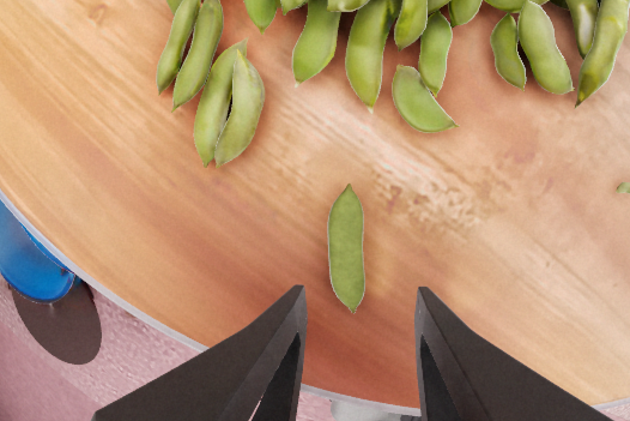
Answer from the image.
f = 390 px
How far into the scene is the green pod near (343, 258), counting from the camera?
Options: 141 millimetres | 96 millimetres | 44 millimetres | 65 millimetres
141 millimetres
how wide the green pod near (343, 258) is?
13 millimetres.
length the green pod near (343, 258) please
Options: 29 millimetres | 19 millimetres | 45 millimetres
45 millimetres
